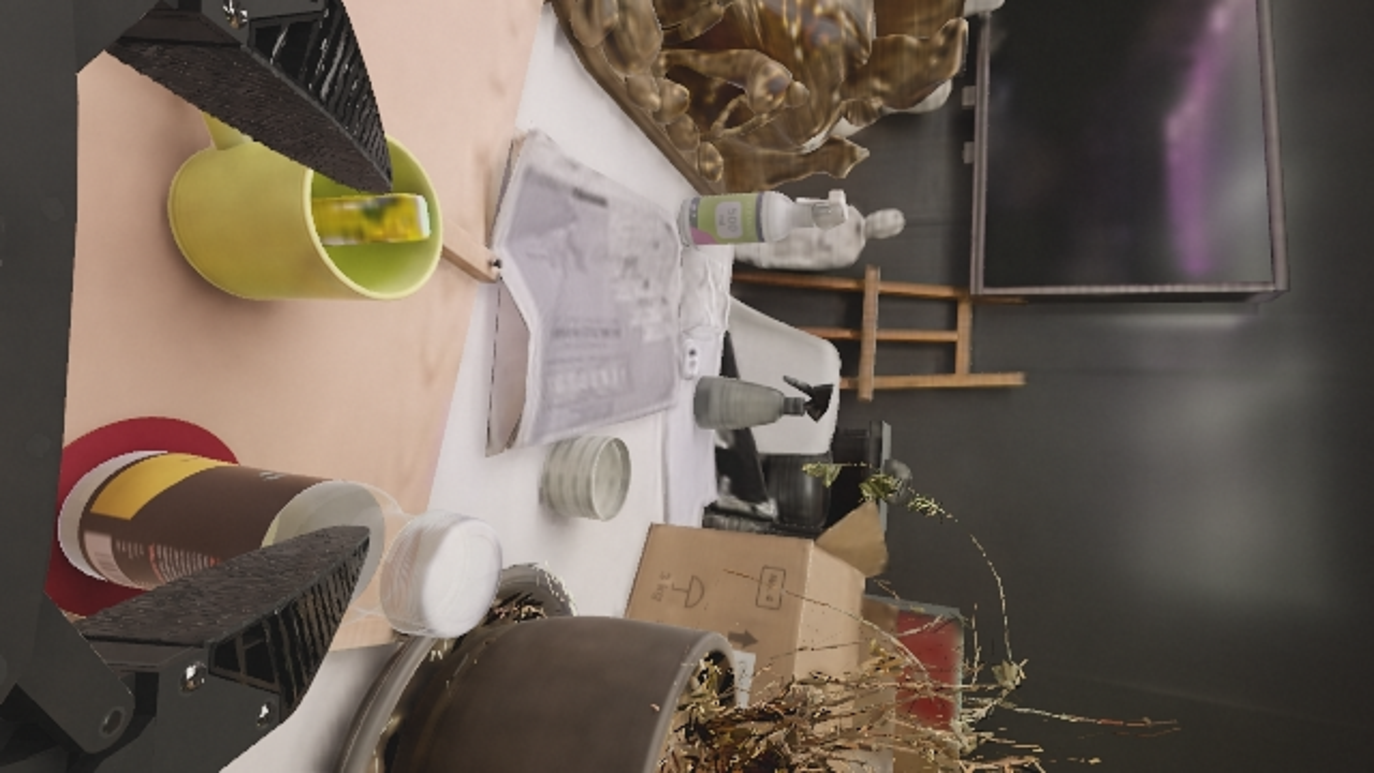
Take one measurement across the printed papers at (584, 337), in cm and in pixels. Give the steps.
Actual span ≈ 26.8 cm
Edges: (583, 433), (586, 165)
Span in pixels = √((586 − 583)² + (433 − 165)²) = 268 px
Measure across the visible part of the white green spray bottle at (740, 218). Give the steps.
Actual span ≈ 23.1 cm
Edges: (678, 223), (847, 211)
Span in pixels = √((847 − 678)² + (223 − 211)²) = 169 px
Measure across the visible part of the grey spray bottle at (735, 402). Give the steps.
Actual span ≈ 13.6 cm
Edges: (693, 402), (783, 402)
Span in pixels = 783 − 693 = 90 px
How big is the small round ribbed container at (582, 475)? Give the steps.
Actual span ≈ 8.0 cm
Edges: (582, 517), (590, 433)
Span in pixels = √((590 − 582)² + (517 − 433)²) = 84 px
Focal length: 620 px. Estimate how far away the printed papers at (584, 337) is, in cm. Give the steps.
Distance = focal length × actual span / span in pixels = 620 × 26.8 / 268 = 62.0 cm
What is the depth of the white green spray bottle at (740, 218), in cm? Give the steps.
Distance = focal length × actual span / span in pixels = 620 × 23.1 / 169 = 84.7 cm
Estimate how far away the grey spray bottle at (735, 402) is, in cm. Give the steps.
Distance = focal length × actual span / span in pixels = 620 × 13.6 / 90 = 93.7 cm
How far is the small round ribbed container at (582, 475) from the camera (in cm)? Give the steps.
Distance = focal length × actual span / span in pixels = 620 × 8.0 / 84 = 59.0 cm
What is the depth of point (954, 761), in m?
0.368
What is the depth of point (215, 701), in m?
0.106
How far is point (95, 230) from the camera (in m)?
0.268
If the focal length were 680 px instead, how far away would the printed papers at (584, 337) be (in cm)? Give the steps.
Distance = focal length × actual span / span in pixels = 680 × 26.8 / 268 = 68.0 cm
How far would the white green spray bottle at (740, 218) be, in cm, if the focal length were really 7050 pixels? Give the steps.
Distance = focal length × actual span / span in pixels = 7050 × 23.1 / 169 = 963.6 cm
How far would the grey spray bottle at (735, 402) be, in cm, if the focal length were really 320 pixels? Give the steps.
Distance = focal length × actual span / span in pixels = 320 × 13.6 / 90 = 48.4 cm
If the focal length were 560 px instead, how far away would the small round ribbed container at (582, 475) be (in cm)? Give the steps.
Distance = focal length × actual span / span in pixels = 560 × 8.0 / 84 = 53.3 cm
